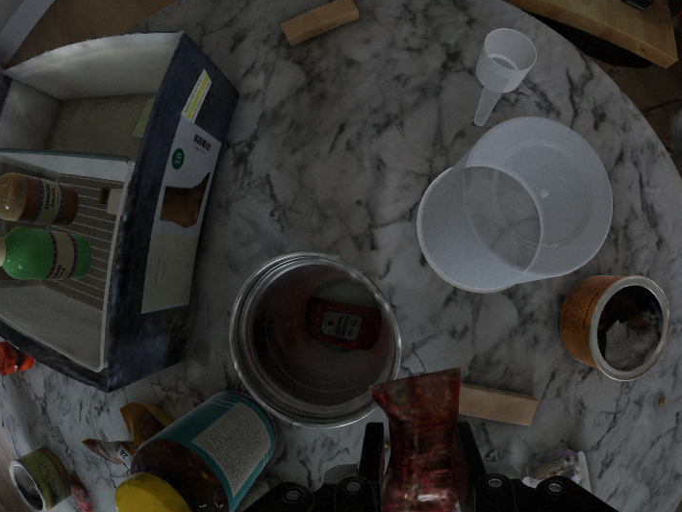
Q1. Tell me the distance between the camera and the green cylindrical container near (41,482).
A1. 313 millimetres

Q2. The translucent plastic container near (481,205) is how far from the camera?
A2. 165 millimetres

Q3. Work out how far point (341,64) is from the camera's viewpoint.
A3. 324 millimetres

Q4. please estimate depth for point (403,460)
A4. 130 millimetres

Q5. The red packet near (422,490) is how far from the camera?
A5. 127 millimetres

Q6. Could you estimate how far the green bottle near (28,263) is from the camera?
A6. 258 millimetres

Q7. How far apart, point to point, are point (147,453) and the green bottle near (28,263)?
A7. 211 millimetres

